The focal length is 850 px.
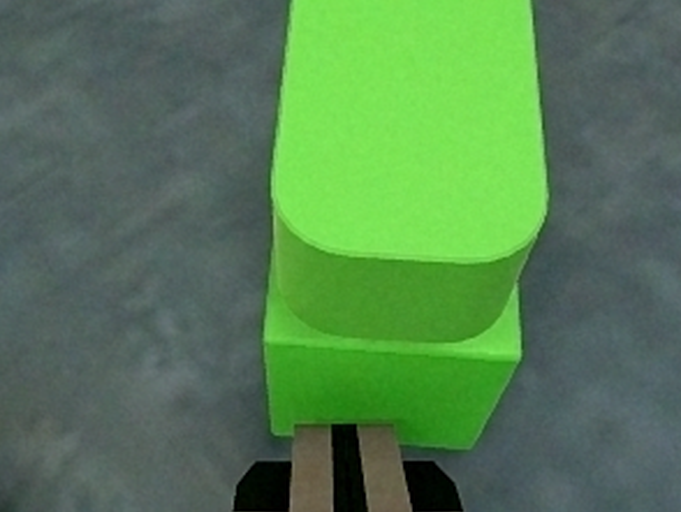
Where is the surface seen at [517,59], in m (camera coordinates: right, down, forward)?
(0.020, -0.023, 0.099)

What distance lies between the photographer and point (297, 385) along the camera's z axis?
114 millimetres

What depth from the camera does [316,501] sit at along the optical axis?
0.323ft

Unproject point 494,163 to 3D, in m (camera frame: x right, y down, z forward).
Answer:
(0.016, -0.010, 0.091)

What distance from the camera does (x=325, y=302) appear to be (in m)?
0.10

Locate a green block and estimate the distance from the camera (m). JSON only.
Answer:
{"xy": [457, 177], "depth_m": 0.090}

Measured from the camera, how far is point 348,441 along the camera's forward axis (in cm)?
11.0

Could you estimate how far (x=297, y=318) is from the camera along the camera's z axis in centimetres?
10.3

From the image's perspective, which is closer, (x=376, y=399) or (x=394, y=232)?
(x=394, y=232)

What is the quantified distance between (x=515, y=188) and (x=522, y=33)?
0.02m

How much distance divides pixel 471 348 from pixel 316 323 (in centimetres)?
1.9

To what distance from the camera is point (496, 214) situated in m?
0.09

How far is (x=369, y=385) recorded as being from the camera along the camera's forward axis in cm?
11.2

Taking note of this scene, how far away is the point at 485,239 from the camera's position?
8.6 cm

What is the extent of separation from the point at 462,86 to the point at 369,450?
46mm

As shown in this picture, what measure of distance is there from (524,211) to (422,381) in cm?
3.1
